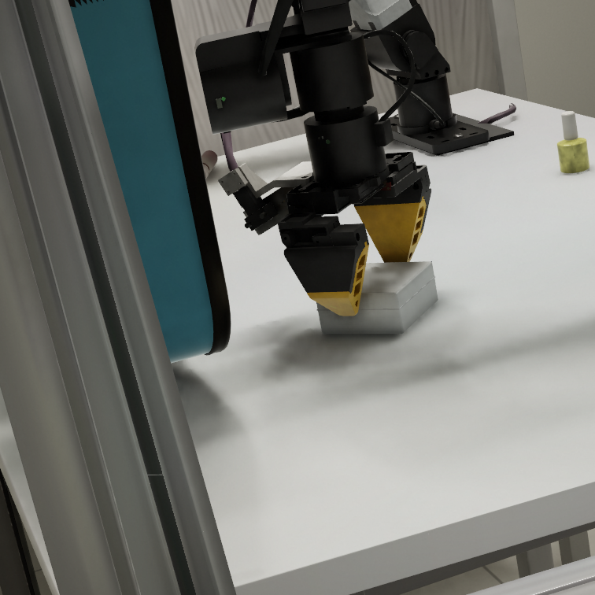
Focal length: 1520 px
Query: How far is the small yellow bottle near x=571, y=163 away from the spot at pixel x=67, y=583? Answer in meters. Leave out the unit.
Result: 0.92
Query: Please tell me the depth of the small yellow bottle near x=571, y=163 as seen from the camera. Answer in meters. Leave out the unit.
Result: 1.51
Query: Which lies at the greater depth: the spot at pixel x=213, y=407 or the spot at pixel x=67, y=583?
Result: spot at pixel x=213, y=407
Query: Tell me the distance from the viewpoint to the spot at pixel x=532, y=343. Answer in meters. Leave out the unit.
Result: 1.10
